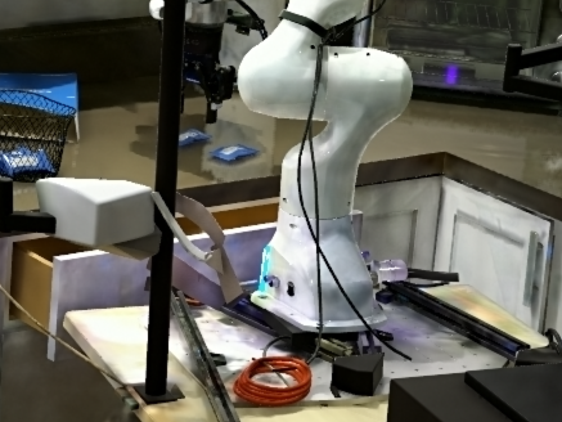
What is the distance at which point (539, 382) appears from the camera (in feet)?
11.469

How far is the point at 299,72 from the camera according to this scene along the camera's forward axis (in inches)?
149.52

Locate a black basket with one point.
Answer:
(27, 176)

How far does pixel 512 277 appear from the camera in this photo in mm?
4474

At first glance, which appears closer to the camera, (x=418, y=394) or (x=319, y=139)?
(x=418, y=394)

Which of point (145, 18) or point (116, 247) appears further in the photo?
point (145, 18)

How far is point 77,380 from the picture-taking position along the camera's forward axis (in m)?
4.205

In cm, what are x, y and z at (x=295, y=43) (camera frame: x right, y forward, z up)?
(2.0, 380.2, 24.3)

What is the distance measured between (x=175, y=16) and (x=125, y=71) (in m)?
1.370

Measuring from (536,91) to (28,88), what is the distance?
108.6cm

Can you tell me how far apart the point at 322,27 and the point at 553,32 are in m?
1.082

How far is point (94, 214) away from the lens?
3.470 m

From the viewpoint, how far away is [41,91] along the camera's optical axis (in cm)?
451.1

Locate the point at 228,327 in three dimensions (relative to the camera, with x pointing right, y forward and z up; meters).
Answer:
(-0.078, 3.905, -0.173)

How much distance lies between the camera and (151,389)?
11.938 feet

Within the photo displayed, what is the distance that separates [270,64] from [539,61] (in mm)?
397

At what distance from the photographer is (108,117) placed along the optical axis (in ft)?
15.037

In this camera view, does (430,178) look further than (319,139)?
Yes
